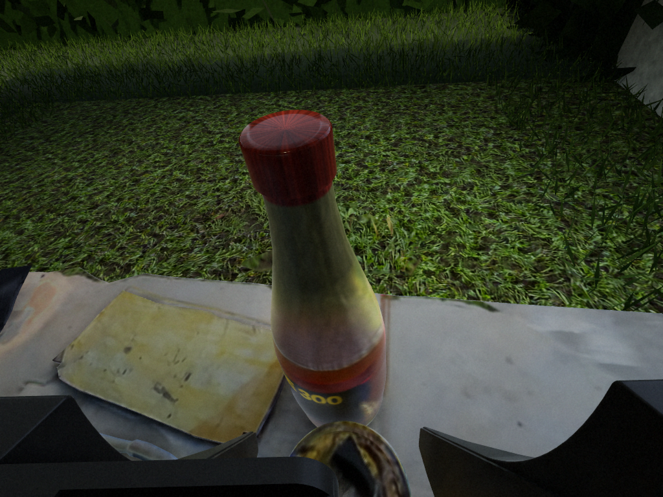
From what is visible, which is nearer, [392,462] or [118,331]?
[392,462]

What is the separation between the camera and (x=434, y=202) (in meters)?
1.562

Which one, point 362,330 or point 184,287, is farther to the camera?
point 184,287

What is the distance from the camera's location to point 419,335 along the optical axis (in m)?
0.270

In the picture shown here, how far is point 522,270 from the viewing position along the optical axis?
1229 mm

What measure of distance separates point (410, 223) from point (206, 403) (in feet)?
4.373

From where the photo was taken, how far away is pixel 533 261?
125.5 centimetres

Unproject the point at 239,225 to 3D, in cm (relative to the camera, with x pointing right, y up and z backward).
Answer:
(-46.4, 11.6, -159.2)

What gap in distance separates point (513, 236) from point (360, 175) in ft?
2.736

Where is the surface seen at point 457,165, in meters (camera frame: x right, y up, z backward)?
(0.702, 0.460, -1.765)

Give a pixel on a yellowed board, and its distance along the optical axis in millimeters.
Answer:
[192,379], 255 millimeters

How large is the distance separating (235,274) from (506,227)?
47.46 inches

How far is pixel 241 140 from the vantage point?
0.094m

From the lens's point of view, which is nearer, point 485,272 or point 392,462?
point 392,462

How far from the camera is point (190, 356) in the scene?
270 millimetres

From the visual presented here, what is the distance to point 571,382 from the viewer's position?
0.232 m

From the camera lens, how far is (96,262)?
59.37 inches

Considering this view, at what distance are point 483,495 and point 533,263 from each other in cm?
138.5
